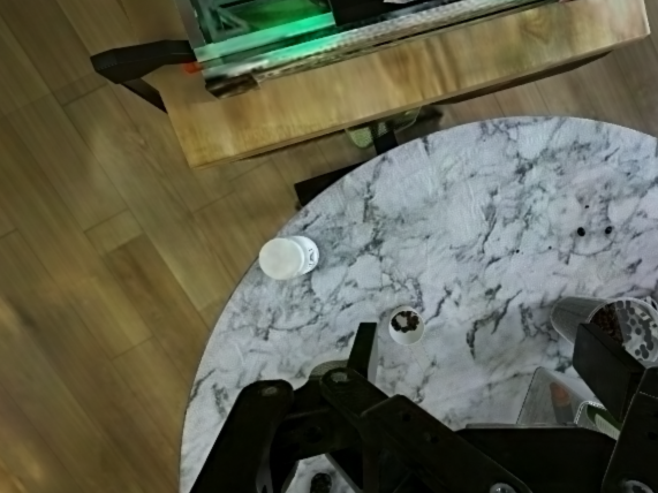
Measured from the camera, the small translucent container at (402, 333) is 50.3 centimeters away.
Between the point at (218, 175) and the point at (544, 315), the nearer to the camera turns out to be the point at (544, 315).
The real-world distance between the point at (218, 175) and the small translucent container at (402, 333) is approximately 96.0 centimeters.
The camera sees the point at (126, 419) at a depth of 135.8 centimeters.
